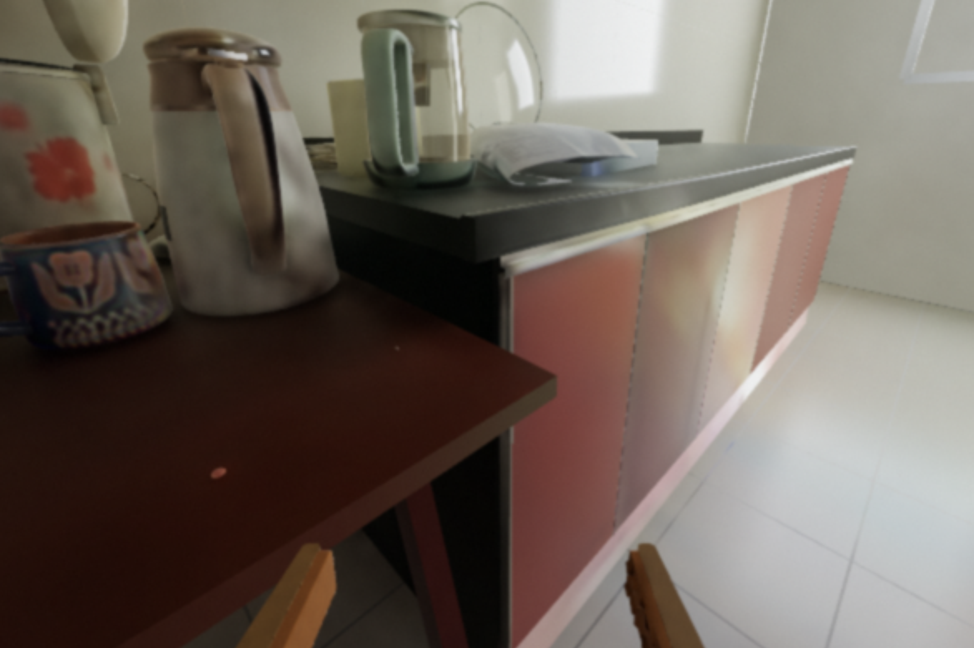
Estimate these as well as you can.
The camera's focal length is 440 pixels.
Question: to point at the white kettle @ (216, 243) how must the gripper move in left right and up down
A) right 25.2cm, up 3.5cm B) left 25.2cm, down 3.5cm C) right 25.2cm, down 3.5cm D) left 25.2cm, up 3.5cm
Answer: D)

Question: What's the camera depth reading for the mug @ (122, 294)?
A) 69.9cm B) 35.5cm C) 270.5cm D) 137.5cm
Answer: B)

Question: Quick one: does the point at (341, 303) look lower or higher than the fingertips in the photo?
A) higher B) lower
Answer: A)

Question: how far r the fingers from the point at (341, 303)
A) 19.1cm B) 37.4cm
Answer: B)

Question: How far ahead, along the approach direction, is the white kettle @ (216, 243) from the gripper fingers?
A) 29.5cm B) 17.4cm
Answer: A)

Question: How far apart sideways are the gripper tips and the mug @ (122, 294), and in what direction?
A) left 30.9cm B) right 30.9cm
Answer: A)

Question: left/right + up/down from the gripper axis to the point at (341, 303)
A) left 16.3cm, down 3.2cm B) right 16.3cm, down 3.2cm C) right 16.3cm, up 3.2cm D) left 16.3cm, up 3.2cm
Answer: A)

